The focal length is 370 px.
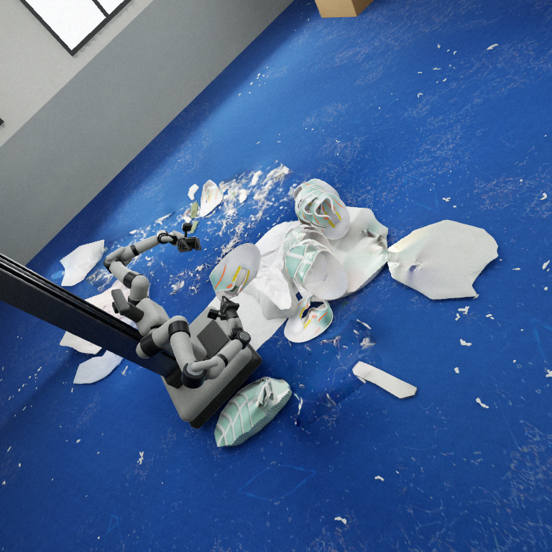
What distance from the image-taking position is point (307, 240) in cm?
185.5

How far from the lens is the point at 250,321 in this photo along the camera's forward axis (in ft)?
7.12

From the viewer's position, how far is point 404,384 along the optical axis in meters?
1.54

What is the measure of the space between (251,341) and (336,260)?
67.4 centimetres

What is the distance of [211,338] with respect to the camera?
196.2cm

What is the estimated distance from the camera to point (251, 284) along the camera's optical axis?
225.7 cm

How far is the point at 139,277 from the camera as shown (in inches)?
68.35

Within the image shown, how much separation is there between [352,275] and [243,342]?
0.70 meters

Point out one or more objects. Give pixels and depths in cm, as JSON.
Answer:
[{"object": "white pinched sheet", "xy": [435, 253], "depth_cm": 175.0}, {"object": "white flat strip", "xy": [410, 391], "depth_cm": 151.8}]

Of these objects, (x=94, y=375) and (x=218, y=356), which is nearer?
(x=218, y=356)

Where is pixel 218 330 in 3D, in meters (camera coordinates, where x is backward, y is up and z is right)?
(-1.973, -0.290, -0.309)

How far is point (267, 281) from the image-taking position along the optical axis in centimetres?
209.3

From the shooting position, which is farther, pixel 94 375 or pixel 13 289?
pixel 94 375

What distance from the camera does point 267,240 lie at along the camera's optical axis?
7.882 ft

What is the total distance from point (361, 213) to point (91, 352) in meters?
2.16

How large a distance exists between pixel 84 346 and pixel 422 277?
2.42 metres

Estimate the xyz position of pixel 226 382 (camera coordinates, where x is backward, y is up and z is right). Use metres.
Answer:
(-1.834, -0.530, -0.245)

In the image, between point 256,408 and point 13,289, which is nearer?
point 13,289
